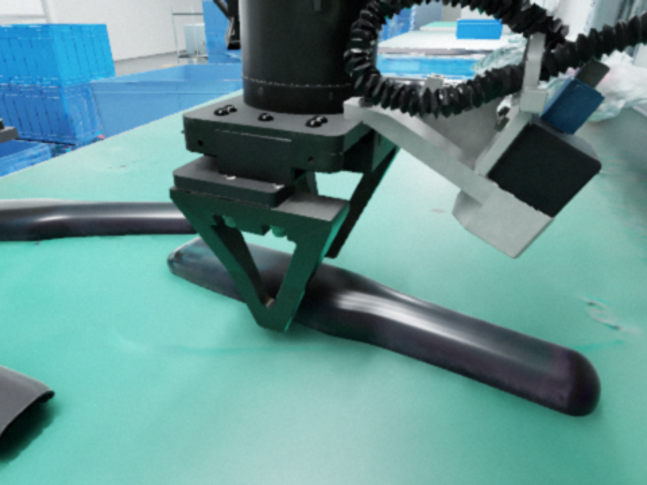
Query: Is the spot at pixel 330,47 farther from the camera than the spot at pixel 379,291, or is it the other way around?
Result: The spot at pixel 379,291
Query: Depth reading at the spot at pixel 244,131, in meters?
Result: ~0.157 m
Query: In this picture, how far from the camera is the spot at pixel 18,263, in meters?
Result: ~0.269 m
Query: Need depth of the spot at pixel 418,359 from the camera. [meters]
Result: ~0.207 m
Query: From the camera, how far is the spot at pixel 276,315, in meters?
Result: ~0.204 m
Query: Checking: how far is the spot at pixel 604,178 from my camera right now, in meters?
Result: ~0.438 m
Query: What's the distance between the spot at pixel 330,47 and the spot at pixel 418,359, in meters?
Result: ~0.138 m
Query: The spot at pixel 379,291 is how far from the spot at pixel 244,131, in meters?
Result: ~0.108 m
